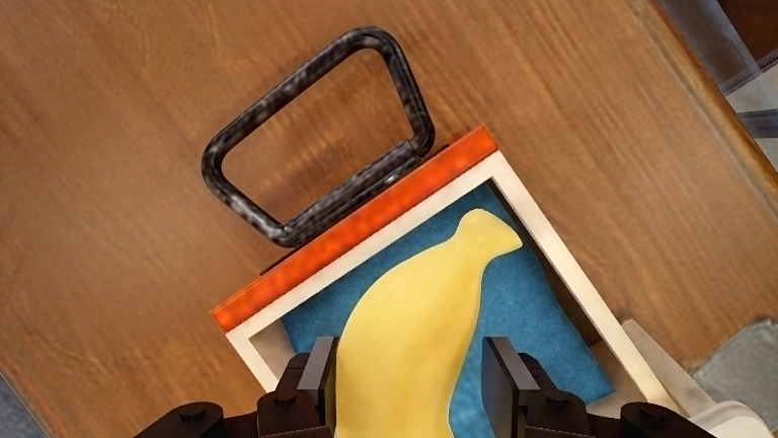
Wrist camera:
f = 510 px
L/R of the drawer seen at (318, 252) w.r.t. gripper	Left
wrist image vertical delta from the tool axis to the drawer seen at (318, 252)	Up 1.3 in
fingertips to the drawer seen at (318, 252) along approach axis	0.8 in
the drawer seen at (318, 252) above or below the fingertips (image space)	Above
